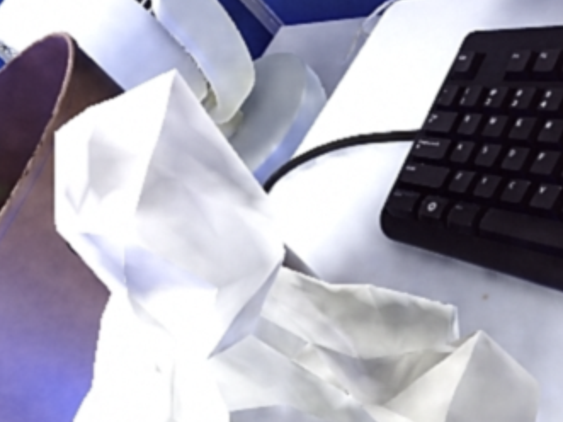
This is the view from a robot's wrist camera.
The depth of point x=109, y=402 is 7.6 centimetres.
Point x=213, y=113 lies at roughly 69.9 centimetres from the camera.
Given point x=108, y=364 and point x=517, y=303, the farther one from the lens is point x=517, y=303.
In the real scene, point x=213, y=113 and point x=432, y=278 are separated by 34.9 centimetres, point to point.
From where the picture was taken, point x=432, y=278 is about 42.7 centimetres away.
